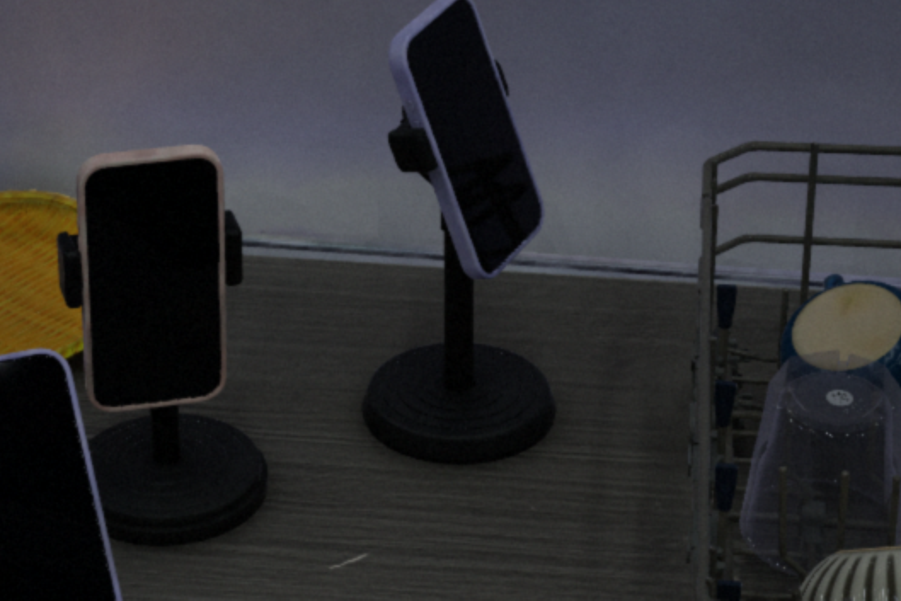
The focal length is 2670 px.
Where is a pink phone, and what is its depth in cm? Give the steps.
Pixel: (131, 215)
Edges: (81, 281), (224, 274)
Size in the image = √((224 − 81)² + (281 − 274)²) = 143 px
True size ≈ 7.5 cm
Distance from the camera = focal length × true size ÷ size in the image = 2670 × 7.5 ÷ 143 = 140.0 cm
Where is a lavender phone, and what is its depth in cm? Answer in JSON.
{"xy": [2, 496], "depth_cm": 129.0}
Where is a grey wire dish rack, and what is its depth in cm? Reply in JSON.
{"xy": [721, 349], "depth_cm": 147.6}
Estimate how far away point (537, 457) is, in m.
1.538
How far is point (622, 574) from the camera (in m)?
1.436
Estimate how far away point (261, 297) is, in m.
1.705
